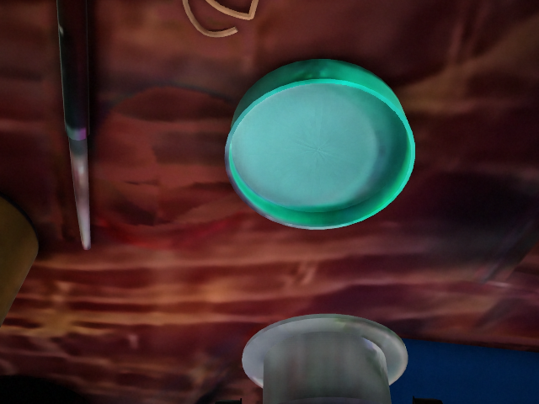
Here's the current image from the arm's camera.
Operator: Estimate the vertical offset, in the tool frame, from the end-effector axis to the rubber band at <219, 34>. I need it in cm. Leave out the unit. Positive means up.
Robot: 12
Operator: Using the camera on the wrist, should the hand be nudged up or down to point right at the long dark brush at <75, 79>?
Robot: up
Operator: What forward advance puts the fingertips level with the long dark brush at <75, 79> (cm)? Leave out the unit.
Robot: 3
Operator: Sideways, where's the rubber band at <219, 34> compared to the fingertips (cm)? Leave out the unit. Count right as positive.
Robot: -4
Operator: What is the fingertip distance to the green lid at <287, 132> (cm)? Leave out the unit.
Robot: 10
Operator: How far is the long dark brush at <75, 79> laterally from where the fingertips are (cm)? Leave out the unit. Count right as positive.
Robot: -8
